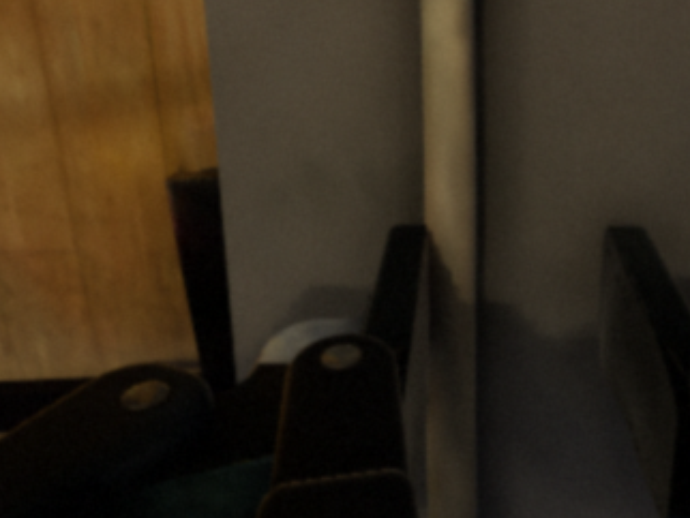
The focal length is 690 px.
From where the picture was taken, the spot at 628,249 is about ten centimetres away.
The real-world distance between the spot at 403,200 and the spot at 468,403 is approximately four centimetres.
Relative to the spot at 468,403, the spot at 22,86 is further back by eighty-two centimetres.
